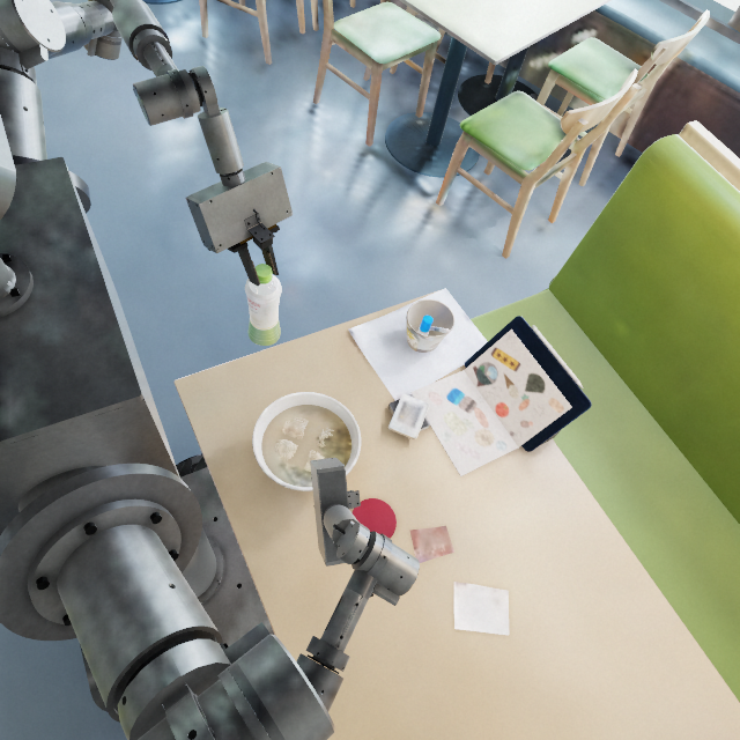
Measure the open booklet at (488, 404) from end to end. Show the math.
Physical size ≈ 27.3 cm
Endpoints: (437, 437), (543, 370)
Size in the image = sqrt((543 - 437)^2 + (437 - 370)^2) = 125 px
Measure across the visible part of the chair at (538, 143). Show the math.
Physical size ≈ 48.4 cm
Endpoints: (484, 108), (576, 167)
Size in the image = sqrt((576 - 484)^2 + (167 - 108)^2) = 109 px
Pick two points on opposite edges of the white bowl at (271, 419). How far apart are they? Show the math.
Physical size ≈ 21.0 cm
Endpoints: (256, 461), (354, 417)
Size in the image = sqrt((354 - 256)^2 + (461 - 417)^2) = 107 px
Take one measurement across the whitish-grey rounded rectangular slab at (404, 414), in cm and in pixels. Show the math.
Physical size ≈ 6.5 cm
Endpoints: (395, 411), (423, 422)
Size in the image = sqrt((423 - 395)^2 + (422 - 411)^2) = 30 px
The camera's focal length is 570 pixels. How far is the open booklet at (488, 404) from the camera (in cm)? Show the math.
Depth = focal length * physical size / size in the image = 570 * 27.3 / 125 = 124.5 cm
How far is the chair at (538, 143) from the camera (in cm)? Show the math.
Depth = focal length * physical size / size in the image = 570 * 48.4 / 109 = 253.1 cm
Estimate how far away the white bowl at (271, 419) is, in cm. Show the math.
Depth = focal length * physical size / size in the image = 570 * 21.0 / 107 = 111.9 cm
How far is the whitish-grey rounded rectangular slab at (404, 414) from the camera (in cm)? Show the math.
Depth = focal length * physical size / size in the image = 570 * 6.5 / 30 = 123.5 cm
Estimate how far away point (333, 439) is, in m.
1.132
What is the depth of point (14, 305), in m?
0.470
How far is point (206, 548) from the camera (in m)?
1.262
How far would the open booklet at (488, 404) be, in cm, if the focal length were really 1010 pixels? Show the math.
Depth = focal length * physical size / size in the image = 1010 * 27.3 / 125 = 220.6 cm
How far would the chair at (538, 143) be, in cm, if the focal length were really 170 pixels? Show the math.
Depth = focal length * physical size / size in the image = 170 * 48.4 / 109 = 75.5 cm
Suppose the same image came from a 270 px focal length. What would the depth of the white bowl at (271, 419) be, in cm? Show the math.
Depth = focal length * physical size / size in the image = 270 * 21.0 / 107 = 53.0 cm
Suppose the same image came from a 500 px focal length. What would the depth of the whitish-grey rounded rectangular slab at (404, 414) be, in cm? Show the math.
Depth = focal length * physical size / size in the image = 500 * 6.5 / 30 = 108.3 cm
